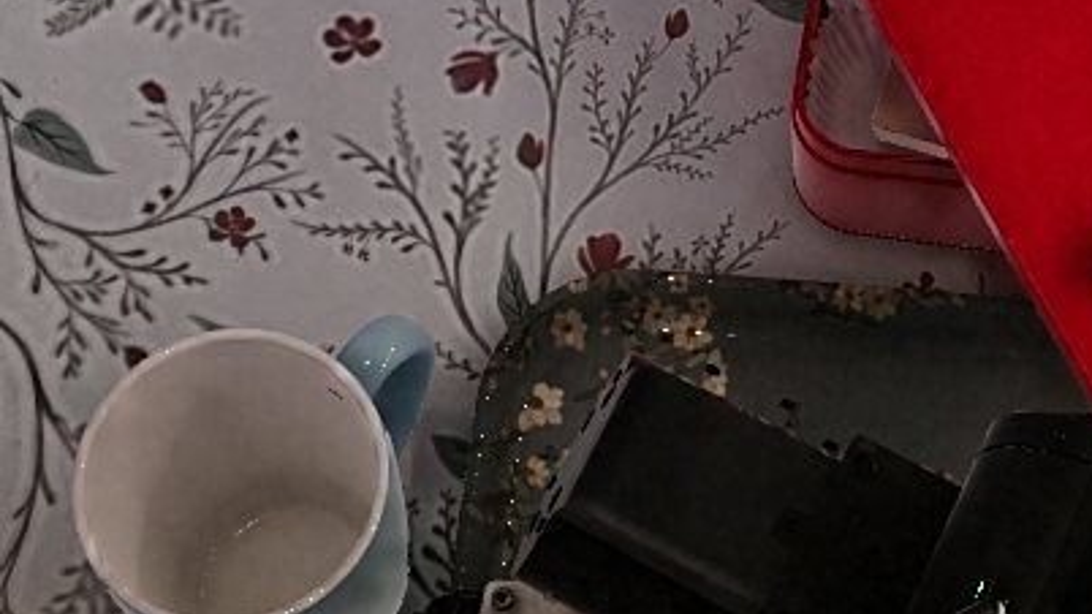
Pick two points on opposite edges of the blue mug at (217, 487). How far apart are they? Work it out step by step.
True size: about 8.5 cm
Opposite edges: (70, 487), (401, 487)
Apparent size = 401 - 70 = 331 px
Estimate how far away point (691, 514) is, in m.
0.713
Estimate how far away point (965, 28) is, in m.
0.954
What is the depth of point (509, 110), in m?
1.045
